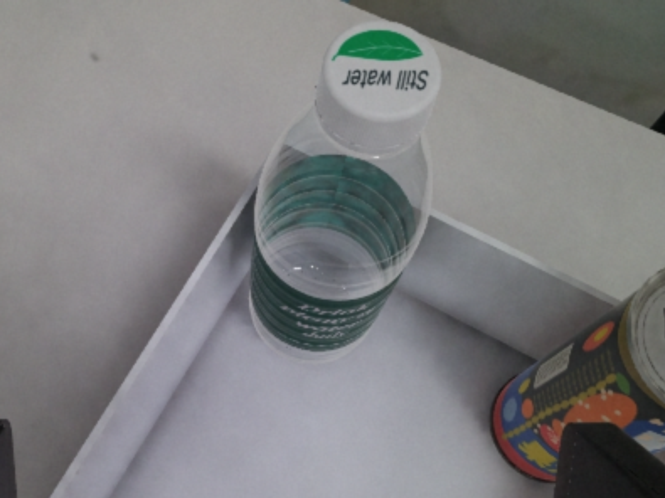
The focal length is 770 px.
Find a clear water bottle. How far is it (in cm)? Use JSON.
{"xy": [317, 216], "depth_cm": 23.6}
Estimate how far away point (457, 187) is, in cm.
40.5
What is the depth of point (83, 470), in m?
0.285
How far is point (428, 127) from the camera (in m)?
0.416
